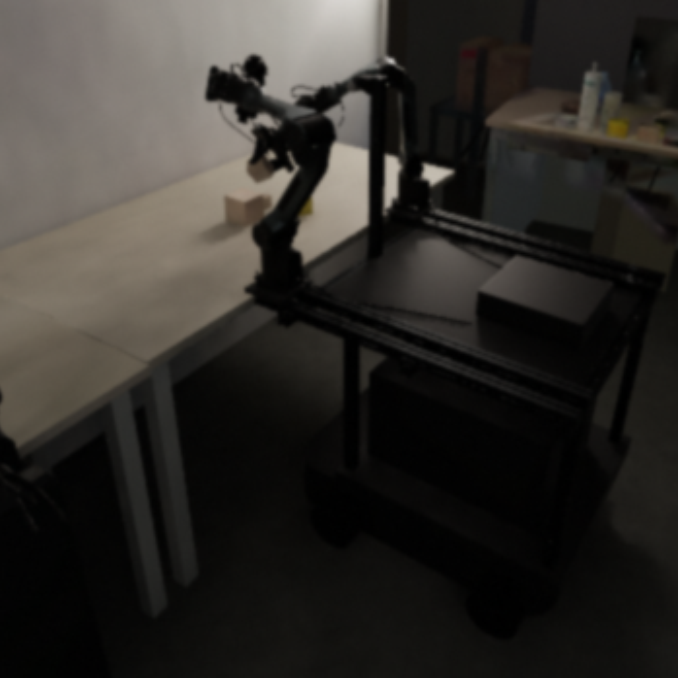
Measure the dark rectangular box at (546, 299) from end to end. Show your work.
Physical size ≈ 27.5 cm
Edge pixels: (489, 280), (601, 319)
Size in the image = √((601 - 489)² + (319 - 280)²) = 119 px
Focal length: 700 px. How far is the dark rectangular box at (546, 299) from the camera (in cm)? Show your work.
Distance from the camera = focal length × physical size / size in the image = 700 × 27.5 / 119 = 161.8 cm
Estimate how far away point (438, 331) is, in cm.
161.0
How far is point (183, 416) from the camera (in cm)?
241.1
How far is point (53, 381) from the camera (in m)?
1.38
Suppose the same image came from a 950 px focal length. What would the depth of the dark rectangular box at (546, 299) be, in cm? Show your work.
Distance from the camera = focal length × physical size / size in the image = 950 × 27.5 / 119 = 219.5 cm
